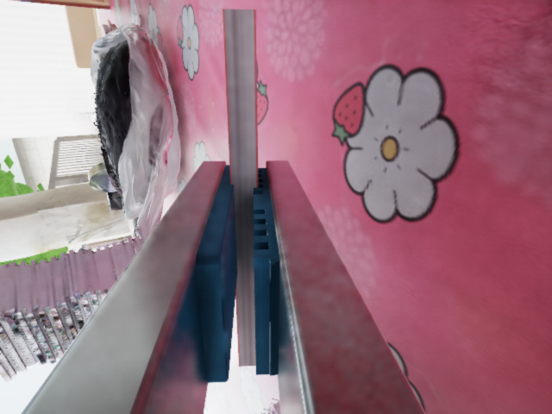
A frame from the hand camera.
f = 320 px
Operator: how far do the fingers have to go forward to get to the plastic bag at (152,139)
In m, please. Roughly is fine.
Robot: Approximately 0.38m.
Operator: Am I to the right of the plastic bag at (152,139), meaning I should slide left? (yes/no)
Robot: Yes.
